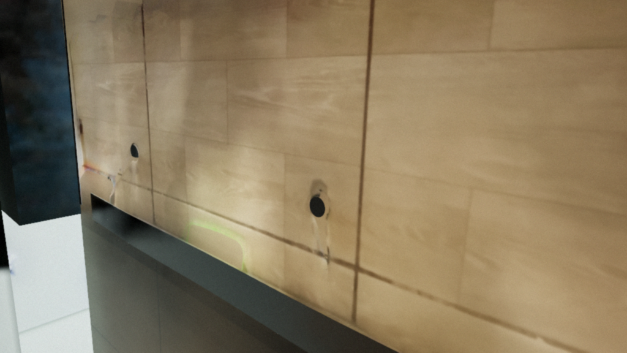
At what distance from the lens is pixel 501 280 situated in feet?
1.33

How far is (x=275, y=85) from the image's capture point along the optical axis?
0.58 metres

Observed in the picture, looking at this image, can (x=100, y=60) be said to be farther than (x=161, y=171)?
Yes

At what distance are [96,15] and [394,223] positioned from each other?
33.58 inches

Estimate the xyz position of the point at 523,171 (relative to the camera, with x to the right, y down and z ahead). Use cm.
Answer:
(19.4, -0.5, 37.9)

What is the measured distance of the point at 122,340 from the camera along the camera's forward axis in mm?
1107

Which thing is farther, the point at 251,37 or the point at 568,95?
the point at 251,37

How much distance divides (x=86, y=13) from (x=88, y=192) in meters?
0.46

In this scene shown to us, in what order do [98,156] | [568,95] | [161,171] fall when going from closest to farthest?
[568,95]
[161,171]
[98,156]

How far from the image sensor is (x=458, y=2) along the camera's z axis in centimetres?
39.7

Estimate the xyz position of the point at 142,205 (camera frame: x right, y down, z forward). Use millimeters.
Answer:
(-380, 65, 913)

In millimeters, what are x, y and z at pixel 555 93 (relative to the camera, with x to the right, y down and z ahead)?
(209, -72, 354)

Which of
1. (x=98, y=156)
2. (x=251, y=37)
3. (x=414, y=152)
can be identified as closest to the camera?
(x=414, y=152)

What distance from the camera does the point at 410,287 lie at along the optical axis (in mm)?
478

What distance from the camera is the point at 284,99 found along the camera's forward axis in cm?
57.2

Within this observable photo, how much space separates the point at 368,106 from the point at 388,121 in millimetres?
33

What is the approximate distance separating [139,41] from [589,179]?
795 millimetres

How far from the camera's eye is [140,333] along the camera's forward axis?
3.352 feet

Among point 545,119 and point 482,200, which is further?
point 482,200

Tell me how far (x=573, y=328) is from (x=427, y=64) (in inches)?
11.19

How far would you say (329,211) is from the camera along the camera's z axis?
0.55 meters

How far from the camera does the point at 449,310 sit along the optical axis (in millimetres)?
449

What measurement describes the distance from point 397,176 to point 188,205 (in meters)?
0.46
